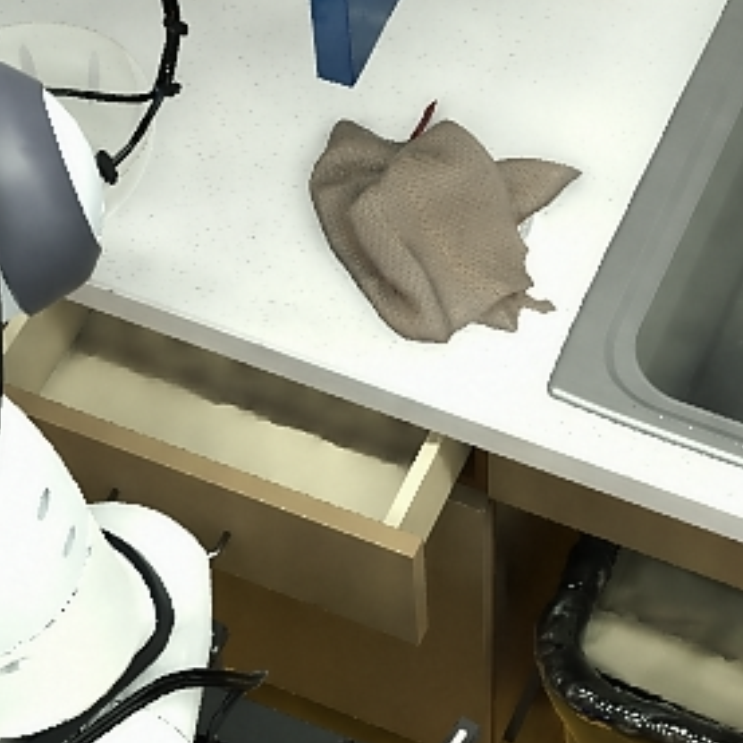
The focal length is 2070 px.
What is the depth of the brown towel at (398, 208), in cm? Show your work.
Physical size: about 19.4 cm
Edge pixels: (313, 167), (528, 272)
Size in the image = sqrt((528 - 313)^2 + (272 - 167)^2) = 239 px
Distance from the camera = focal length * physical size / size in the image = 2070 * 19.4 / 239 = 168.0 cm
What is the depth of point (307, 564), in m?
1.648
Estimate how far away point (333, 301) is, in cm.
163.5
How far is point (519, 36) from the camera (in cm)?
178.6
